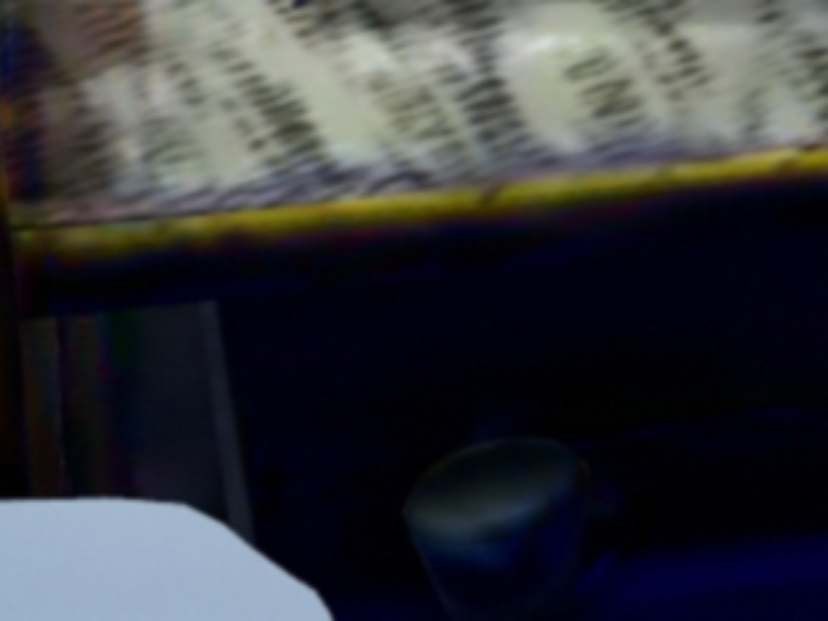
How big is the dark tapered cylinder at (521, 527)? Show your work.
Physical size ≈ 5.0 cm
Edge pixels: (428, 571), (587, 497)
Size in pixels = √((587 − 428)² + (571 − 497)²) = 175 px
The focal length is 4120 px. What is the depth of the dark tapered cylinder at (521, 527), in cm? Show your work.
Distance = focal length × physical size ÷ size in pixels = 4120 × 5.0 ÷ 175 = 117.7 cm
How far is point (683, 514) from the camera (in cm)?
122.2
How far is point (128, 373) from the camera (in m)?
1.453
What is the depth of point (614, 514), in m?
1.228
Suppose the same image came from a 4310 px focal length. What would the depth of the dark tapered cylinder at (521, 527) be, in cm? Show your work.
Distance = focal length × physical size ÷ size in pixels = 4310 × 5.0 ÷ 175 = 123.1 cm
